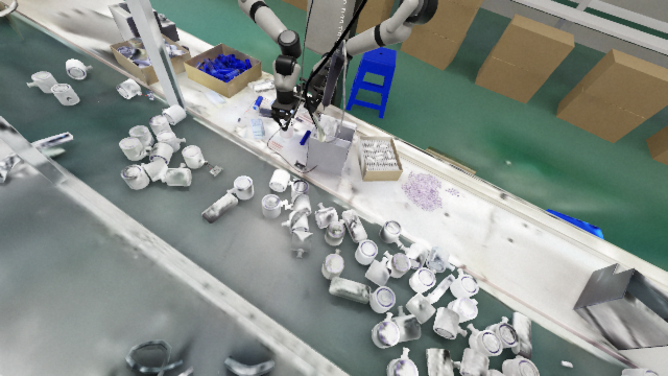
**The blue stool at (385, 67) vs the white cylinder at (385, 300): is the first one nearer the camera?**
no

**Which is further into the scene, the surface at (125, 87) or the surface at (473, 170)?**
the surface at (473, 170)

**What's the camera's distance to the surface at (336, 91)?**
approx. 53.3 inches

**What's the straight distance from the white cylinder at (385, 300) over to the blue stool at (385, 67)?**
approx. 69.5 inches

